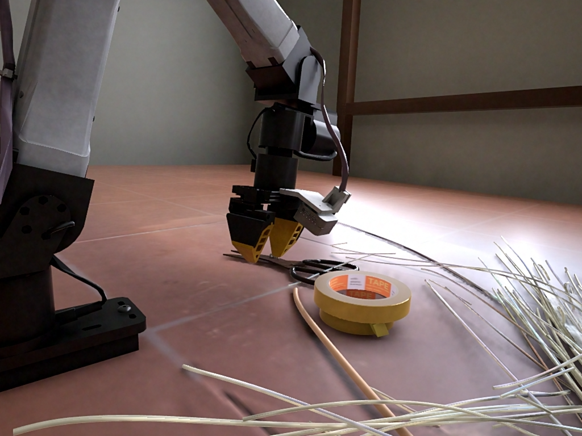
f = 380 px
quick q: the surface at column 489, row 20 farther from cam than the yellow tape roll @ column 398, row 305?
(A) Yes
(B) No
(A)
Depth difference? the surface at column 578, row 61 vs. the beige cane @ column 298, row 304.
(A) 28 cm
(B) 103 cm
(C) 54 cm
(B)
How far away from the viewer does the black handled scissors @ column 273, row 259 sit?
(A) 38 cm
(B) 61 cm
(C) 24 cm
(B)
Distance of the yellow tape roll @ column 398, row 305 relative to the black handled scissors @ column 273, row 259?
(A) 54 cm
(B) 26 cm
(B)
